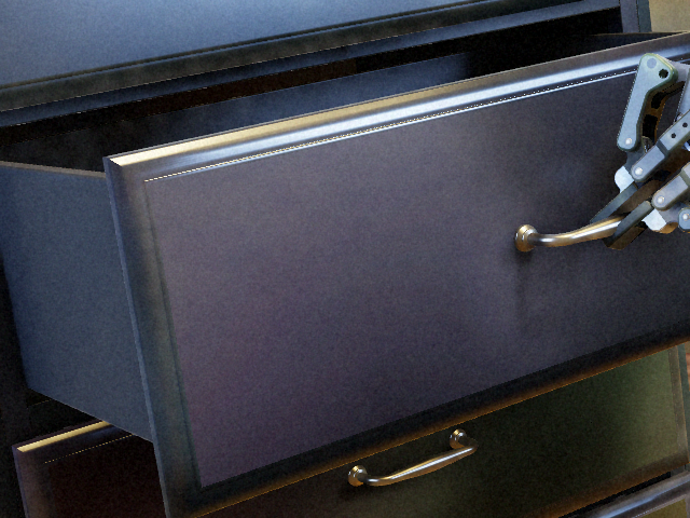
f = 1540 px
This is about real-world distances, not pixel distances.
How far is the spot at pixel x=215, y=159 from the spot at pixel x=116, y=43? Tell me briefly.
It comes to 255 millimetres.
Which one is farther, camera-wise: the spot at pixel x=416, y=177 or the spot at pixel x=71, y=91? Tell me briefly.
Farther: the spot at pixel x=71, y=91
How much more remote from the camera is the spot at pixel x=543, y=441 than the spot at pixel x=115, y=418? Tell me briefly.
Just about 355 millimetres.
